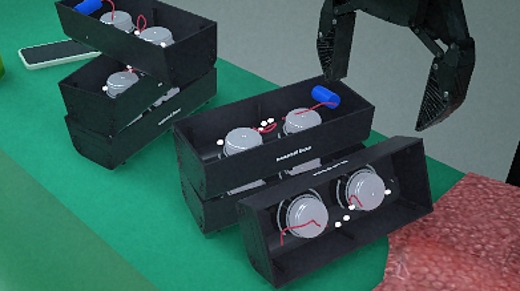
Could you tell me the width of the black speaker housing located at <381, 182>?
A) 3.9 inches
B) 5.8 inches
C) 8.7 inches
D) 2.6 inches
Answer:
A
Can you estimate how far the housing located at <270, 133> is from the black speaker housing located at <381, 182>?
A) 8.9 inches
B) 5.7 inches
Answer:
B
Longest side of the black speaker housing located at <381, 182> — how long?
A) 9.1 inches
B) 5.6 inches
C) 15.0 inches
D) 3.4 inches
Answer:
A
